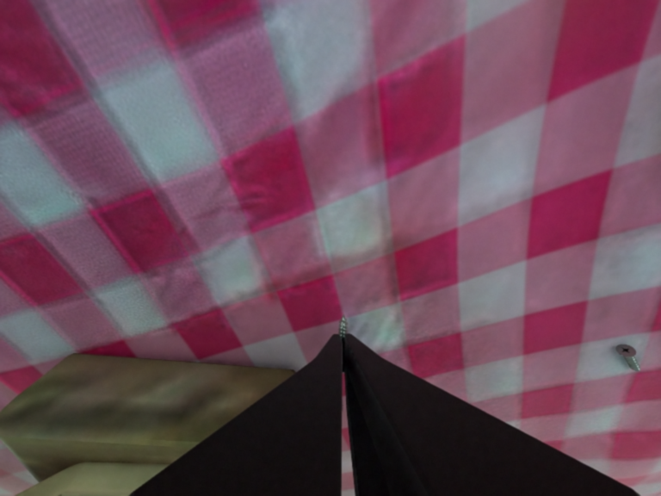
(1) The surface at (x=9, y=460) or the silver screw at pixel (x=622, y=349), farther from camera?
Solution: The surface at (x=9, y=460).
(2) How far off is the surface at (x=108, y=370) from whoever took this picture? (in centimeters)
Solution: 11.3 cm.
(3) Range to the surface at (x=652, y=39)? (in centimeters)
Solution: 6.6 cm.
